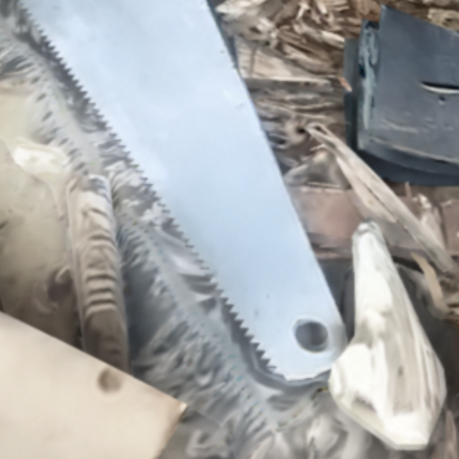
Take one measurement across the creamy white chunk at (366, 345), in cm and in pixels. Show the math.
Actual span ≈ 3.1 cm
Endpoints: (337, 359), (419, 322)
Apparent span = √((419 − 337)² + (359 − 322)²) = 90 px
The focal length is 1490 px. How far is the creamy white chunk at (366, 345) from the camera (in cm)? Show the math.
Depth = focal length × actual span ÷ apparent span = 1490 × 3.1 ÷ 90 = 51.3 cm
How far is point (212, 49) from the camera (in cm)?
59.4
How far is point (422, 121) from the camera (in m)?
0.560
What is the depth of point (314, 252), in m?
0.530
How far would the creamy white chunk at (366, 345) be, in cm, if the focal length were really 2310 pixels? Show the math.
Depth = focal length × actual span ÷ apparent span = 2310 × 3.1 ÷ 90 = 79.6 cm
